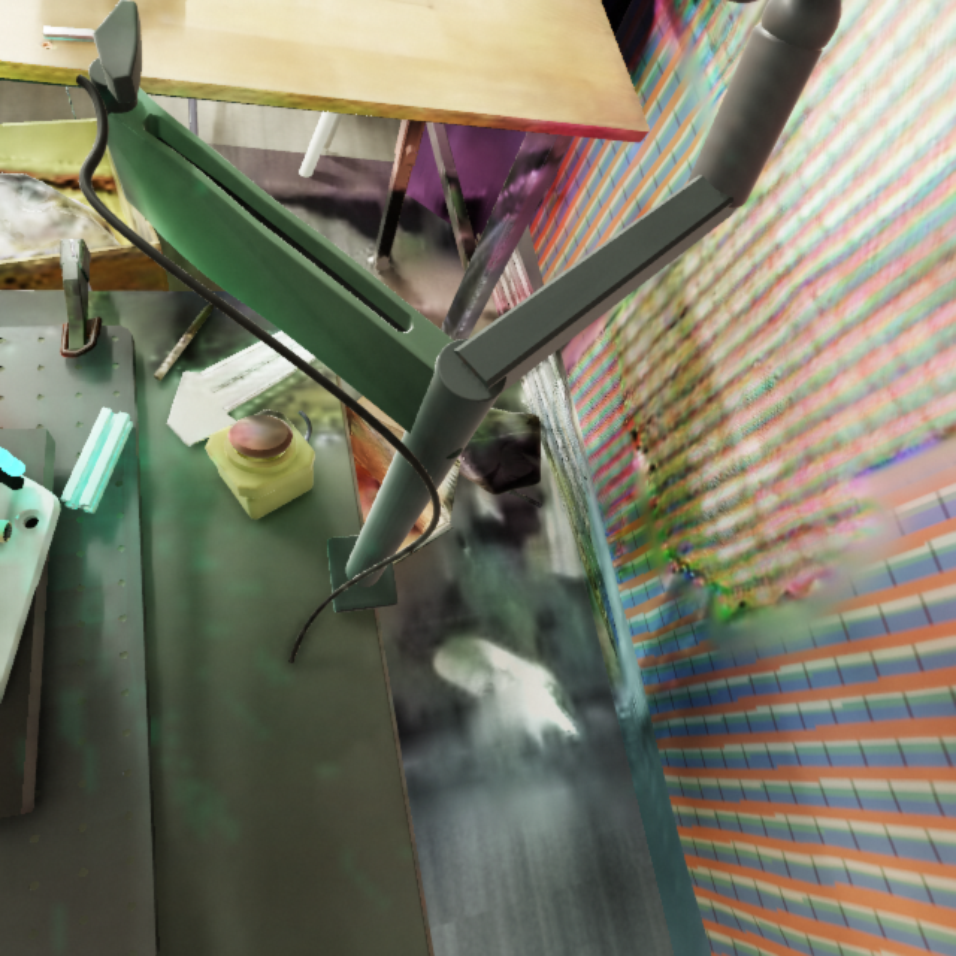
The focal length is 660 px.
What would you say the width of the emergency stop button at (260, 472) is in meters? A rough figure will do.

0.07 m.

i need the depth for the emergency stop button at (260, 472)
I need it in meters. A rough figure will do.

0.47 m.

